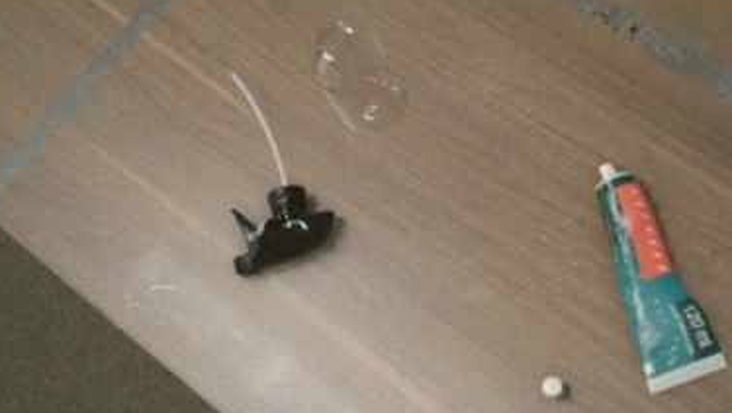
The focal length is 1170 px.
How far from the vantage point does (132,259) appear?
40.21 inches

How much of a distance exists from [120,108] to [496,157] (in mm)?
346

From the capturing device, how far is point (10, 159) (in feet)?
3.547

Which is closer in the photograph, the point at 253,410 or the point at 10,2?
the point at 253,410

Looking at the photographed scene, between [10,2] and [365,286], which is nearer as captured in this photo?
[365,286]

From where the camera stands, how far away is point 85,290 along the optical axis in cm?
102.3

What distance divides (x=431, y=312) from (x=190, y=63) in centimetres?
32.4

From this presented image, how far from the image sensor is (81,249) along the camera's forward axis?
1036 millimetres

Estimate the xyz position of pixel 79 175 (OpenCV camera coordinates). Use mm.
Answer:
(-253, -28, 1059)

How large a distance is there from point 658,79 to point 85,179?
0.506 meters

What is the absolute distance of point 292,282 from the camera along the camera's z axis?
3.211 feet

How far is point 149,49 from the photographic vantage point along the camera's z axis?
3.547 feet

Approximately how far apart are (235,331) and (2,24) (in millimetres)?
390

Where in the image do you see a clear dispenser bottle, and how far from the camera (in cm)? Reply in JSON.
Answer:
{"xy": [343, 67], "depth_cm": 89.5}

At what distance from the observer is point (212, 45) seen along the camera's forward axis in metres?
1.067

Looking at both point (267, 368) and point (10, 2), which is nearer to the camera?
point (267, 368)

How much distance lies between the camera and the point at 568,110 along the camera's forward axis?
0.965m

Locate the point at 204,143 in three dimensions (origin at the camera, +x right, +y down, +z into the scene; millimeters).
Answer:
(-141, -55, 1038)
